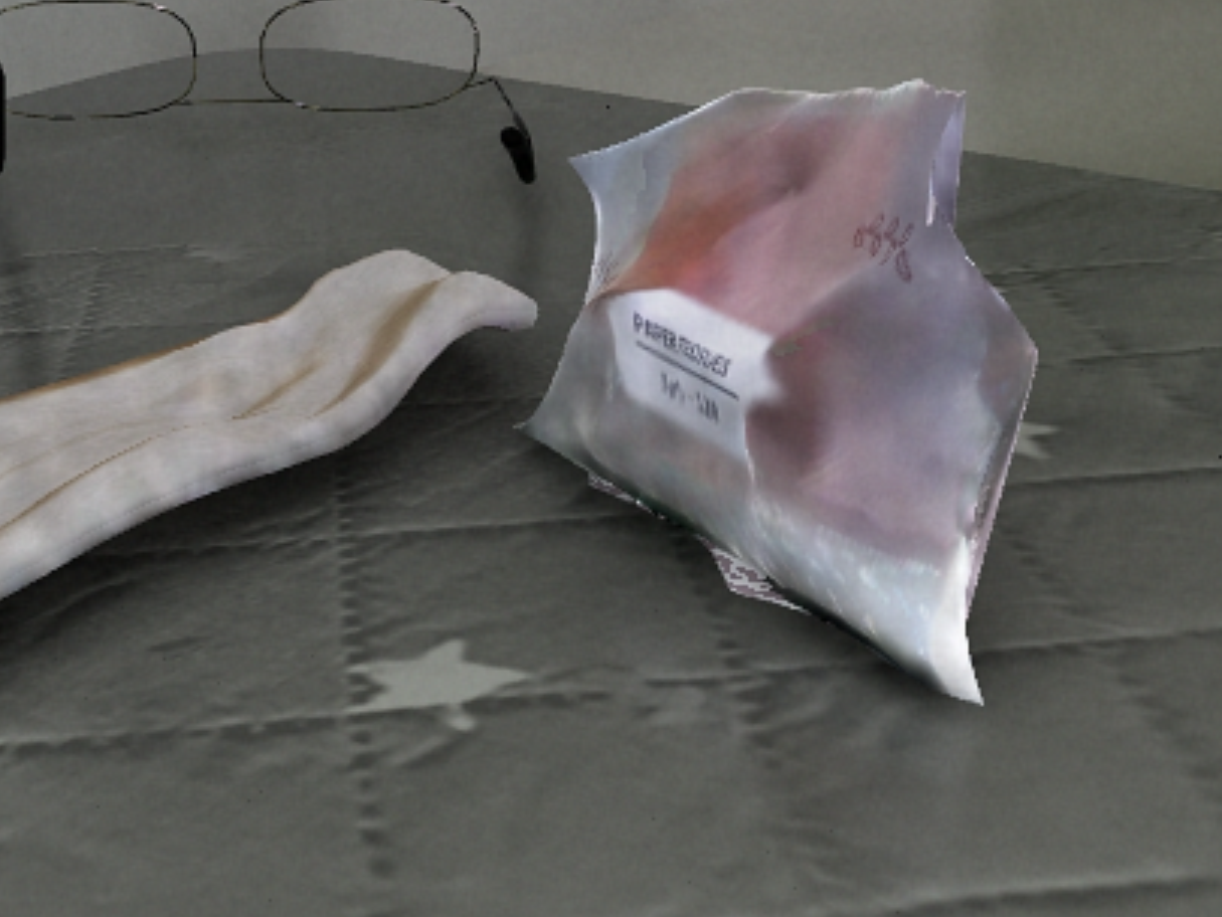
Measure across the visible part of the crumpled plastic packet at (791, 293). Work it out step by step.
Real size ≈ 8.3 cm
Opposite edges: (743, 593), (823, 94)
Apparent size = sqrt((823 - 743)^2 + (593 - 94)^2) = 505 px
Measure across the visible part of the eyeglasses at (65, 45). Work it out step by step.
Real size ≈ 3.7 cm
Opposite edges: (49, 0), (91, 117)
Apparent size = sqrt((91 - 49)^2 + (117 - 0)^2) = 124 px
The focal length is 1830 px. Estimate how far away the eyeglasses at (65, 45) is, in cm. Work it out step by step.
Depth = focal length * real size / apparent size = 1830 * 3.7 / 124 = 54.6 cm
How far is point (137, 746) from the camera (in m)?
0.24
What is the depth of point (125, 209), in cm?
45.8
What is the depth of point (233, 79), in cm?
58.9
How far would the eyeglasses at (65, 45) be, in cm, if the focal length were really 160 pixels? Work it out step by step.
Depth = focal length * real size / apparent size = 160 * 3.7 / 124 = 4.8 cm
